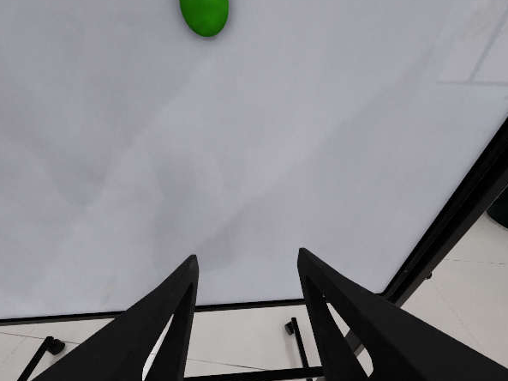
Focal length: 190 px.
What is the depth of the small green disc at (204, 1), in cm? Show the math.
Real size ≈ 3.0 cm
Opposite edges: (179, 1), (228, 1)
Size in pixels = 228 - 179 = 49 px
Distance from the camera = focal length × real size / size in pixels = 190 × 3.0 / 49 = 11.6 cm
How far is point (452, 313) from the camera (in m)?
1.128
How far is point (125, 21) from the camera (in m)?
0.126
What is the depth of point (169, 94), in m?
0.151
